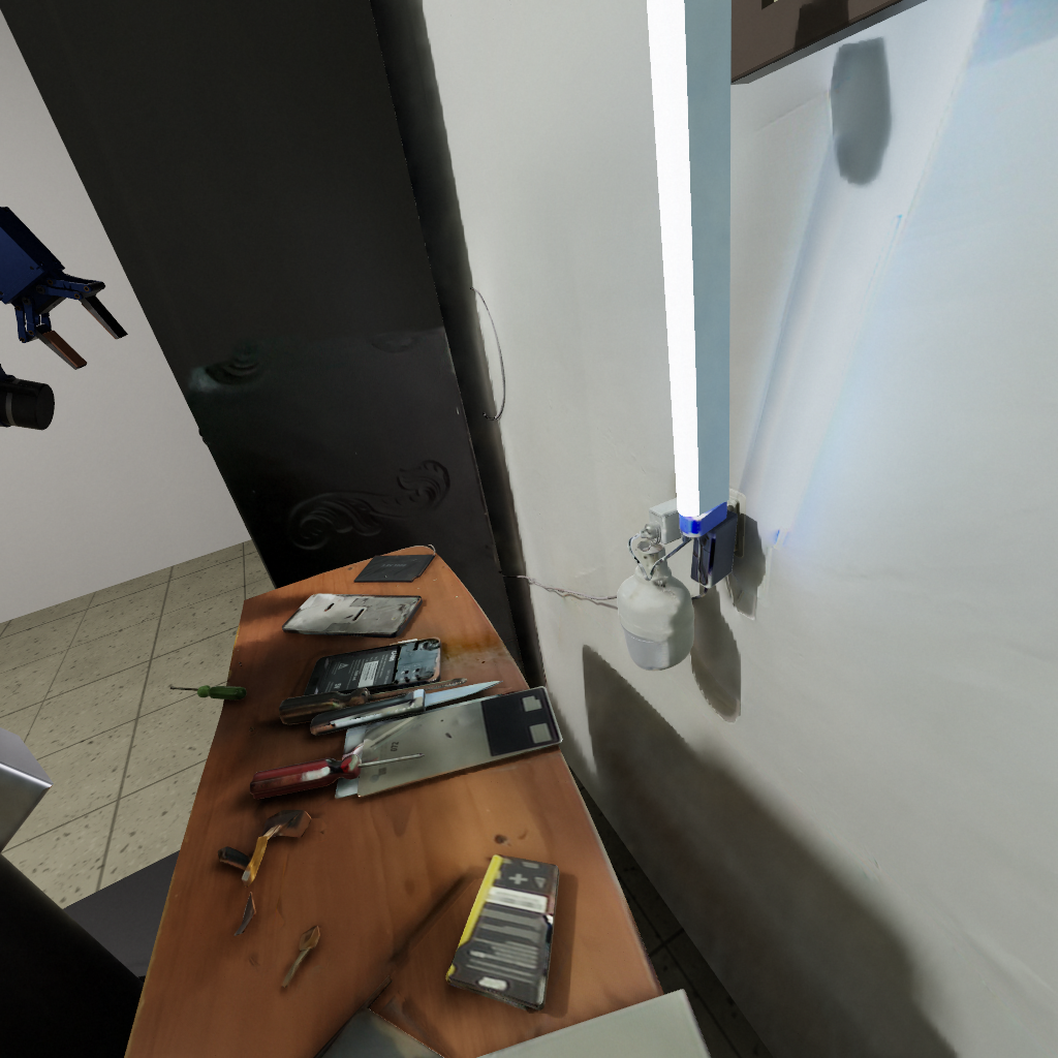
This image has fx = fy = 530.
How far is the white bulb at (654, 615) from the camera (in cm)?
50.9
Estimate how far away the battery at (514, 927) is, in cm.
30.2
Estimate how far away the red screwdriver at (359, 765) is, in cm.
39.9
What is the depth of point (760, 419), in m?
0.40
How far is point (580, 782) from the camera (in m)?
1.21
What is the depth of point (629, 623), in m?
0.51
